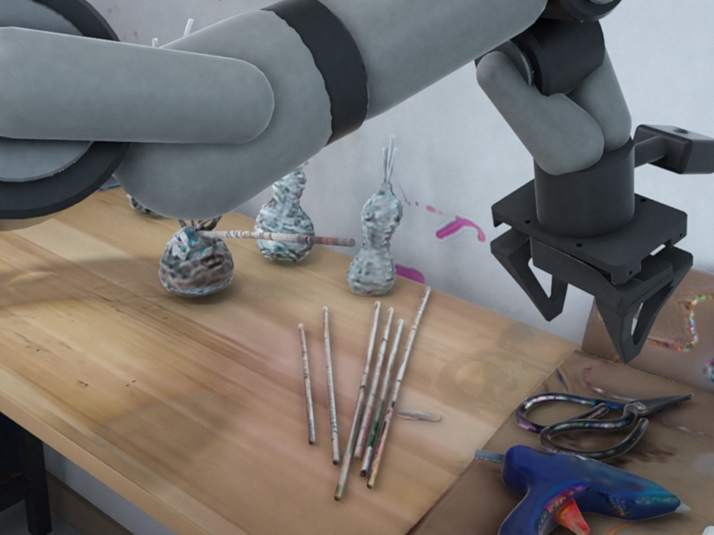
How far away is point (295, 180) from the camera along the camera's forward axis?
89.5cm

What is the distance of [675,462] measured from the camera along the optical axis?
0.646 metres

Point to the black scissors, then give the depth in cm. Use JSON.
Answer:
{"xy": [601, 408], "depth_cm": 69.3}

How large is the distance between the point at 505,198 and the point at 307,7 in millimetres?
239

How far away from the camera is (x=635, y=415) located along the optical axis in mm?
681

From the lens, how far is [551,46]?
468 mm

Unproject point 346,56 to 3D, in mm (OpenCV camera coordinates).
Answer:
(-4, -86, 360)

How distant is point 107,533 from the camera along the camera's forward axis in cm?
151.8

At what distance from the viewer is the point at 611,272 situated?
0.493 m

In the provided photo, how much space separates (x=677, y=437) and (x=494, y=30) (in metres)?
0.401

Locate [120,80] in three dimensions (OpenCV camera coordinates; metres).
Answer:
(-0.078, -0.062, 0.294)

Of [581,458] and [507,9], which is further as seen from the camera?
[581,458]

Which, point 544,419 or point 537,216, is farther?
point 544,419

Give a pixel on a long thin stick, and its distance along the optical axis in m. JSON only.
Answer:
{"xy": [295, 238], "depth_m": 0.656}

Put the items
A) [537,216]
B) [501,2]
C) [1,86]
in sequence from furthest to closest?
[537,216]
[501,2]
[1,86]

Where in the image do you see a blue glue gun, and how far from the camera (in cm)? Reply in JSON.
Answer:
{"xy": [549, 496], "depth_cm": 56.7}

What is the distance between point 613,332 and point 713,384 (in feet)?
0.828

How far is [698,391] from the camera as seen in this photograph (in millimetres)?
738

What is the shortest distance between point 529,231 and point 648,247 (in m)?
0.071

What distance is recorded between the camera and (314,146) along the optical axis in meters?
0.367
